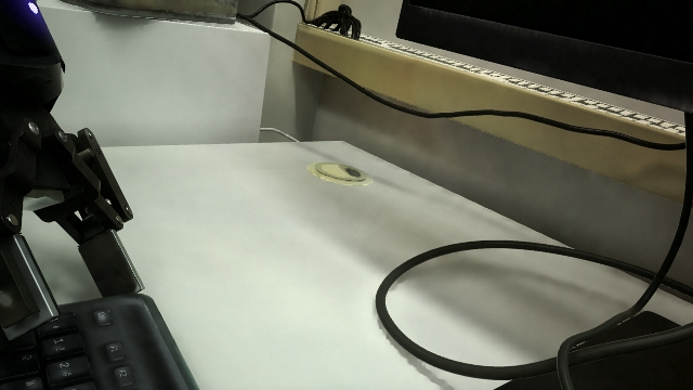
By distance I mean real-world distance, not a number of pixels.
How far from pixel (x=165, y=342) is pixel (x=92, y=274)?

0.072 metres

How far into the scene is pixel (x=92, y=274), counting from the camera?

0.342 metres

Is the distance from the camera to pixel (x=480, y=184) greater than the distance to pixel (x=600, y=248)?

Yes

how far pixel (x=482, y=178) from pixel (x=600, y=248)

0.160 metres

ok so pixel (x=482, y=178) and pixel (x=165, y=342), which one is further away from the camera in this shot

Pixel (x=482, y=178)

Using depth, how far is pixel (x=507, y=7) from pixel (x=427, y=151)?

0.448 metres

